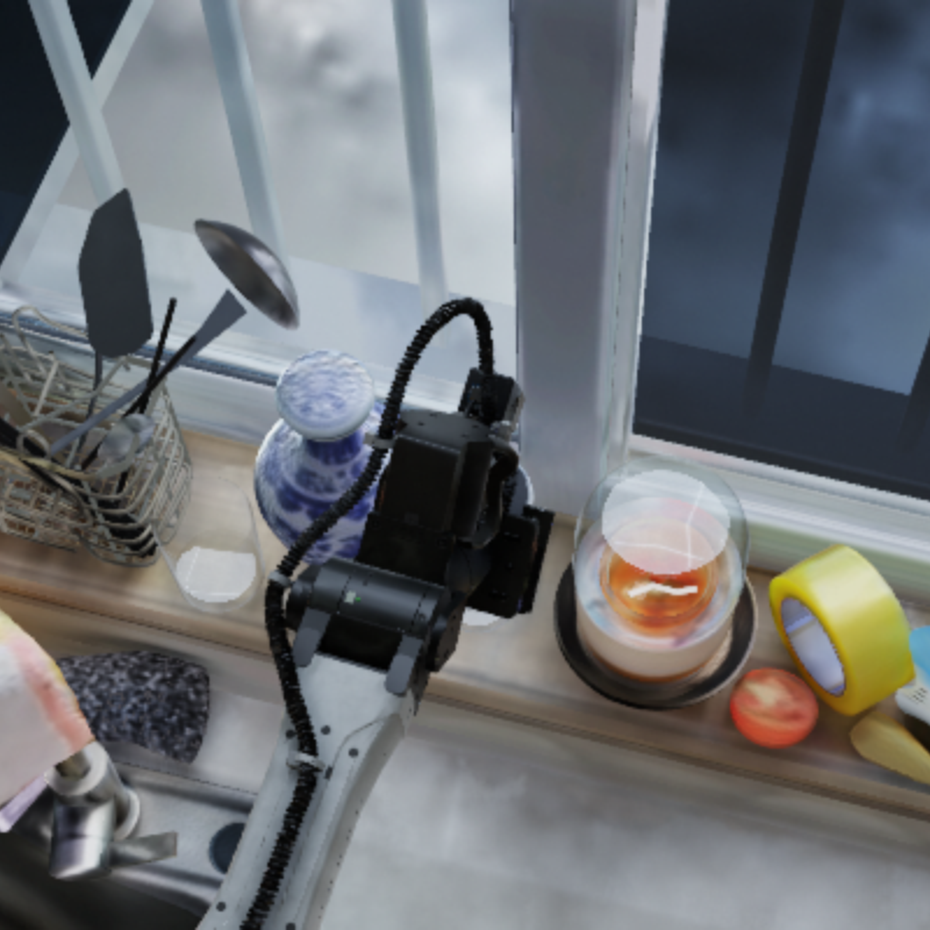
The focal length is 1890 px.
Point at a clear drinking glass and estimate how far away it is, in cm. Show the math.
Pixel: (226, 568)
Edge pixels: (188, 479), (231, 608)
Size in pixels = sqrt((231 - 188)^2 + (608 - 479)^2) = 136 px
Real size ≈ 10.2 cm
Depth = focal length * real size / size in pixels = 1890 * 10.2 / 136 = 141.8 cm
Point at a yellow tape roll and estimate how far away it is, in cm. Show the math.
Pixel: (840, 605)
Edge pixels: (803, 560), (885, 697)
Size in pixels = sqrt((885 - 803)^2 + (697 - 560)^2) = 160 px
Real size ≈ 11.1 cm
Depth = focal length * real size / size in pixels = 1890 * 11.1 / 160 = 131.1 cm
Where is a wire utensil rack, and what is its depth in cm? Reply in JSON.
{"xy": [129, 431], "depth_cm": 128.1}
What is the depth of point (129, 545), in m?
1.375
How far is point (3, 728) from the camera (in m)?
1.133
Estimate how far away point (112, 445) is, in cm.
130.7
